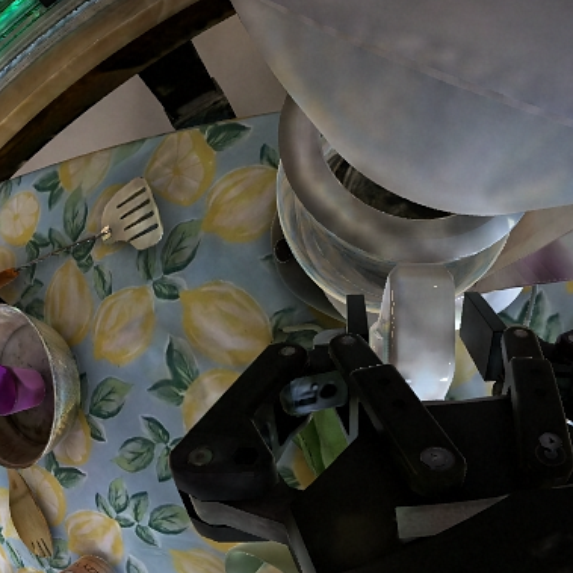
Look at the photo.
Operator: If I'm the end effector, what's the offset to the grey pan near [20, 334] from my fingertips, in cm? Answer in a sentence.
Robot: Relative to the gripper's fingertips, the grey pan near [20, 334] is positioned 37.8 centimeters to the left, 10.5 centimeters down and 13.7 centimeters forward.
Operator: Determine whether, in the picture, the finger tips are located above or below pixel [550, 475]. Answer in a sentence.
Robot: In the picture, the finger tips are above pixel [550, 475].
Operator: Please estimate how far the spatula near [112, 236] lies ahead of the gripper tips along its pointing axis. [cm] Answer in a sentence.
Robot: Along where the gripper points, the separation between its tips and the spatula near [112, 236] is 17.8 centimeters.
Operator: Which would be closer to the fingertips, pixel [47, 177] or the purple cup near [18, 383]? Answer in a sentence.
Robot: The jaws are nearer to one of pixel [47, 177] and the purple cup near [18, 383], namely the purple cup near [18, 383].
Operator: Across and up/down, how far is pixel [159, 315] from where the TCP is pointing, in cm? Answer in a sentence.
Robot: Before approaching pixel [159, 315], the arm must first move 19.5 centimeters to the left and 7.8 centimeters down.
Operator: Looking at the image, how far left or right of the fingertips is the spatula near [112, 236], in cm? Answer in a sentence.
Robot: Lining my fingers up with the spatula near [112, 236] takes a sideways move of 25.0 centimeters to the left.
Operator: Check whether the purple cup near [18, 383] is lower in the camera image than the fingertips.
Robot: Yes.
